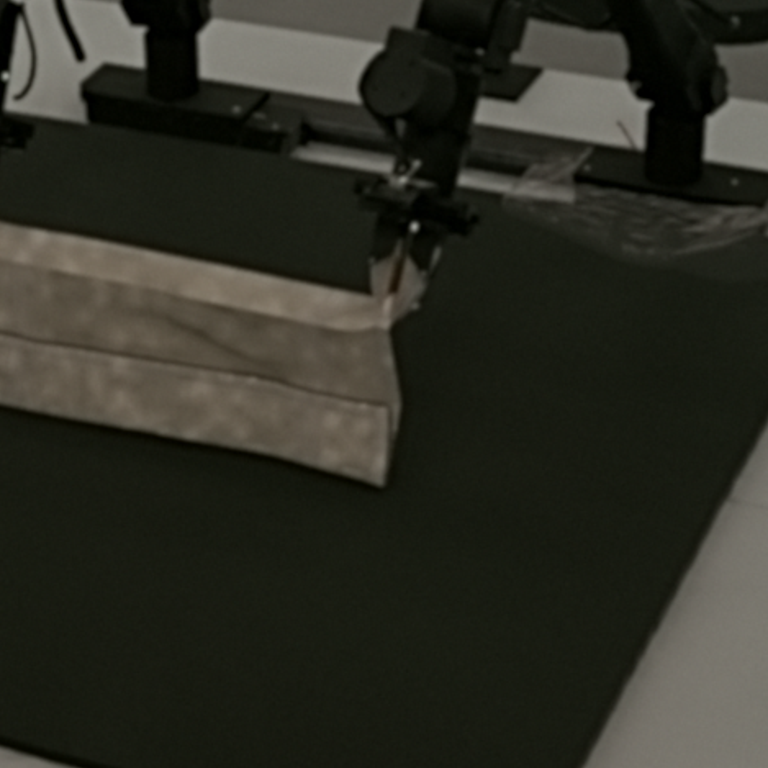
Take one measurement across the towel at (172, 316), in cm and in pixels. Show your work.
True size ~ 16.0 cm
Opposite edges: (151, 430), (184, 255)
Size in the image = sqrt((184 - 151)**2 + (430 - 255)**2) = 178 px
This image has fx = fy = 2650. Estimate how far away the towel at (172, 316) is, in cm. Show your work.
Distance = focal length * true size / size in the image = 2650 * 16.0 / 178 = 238.2 cm
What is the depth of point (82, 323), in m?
2.390
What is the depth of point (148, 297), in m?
2.341
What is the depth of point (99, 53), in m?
3.122
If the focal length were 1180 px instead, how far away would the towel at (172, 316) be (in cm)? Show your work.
Distance = focal length * true size / size in the image = 1180 * 16.0 / 178 = 106.1 cm
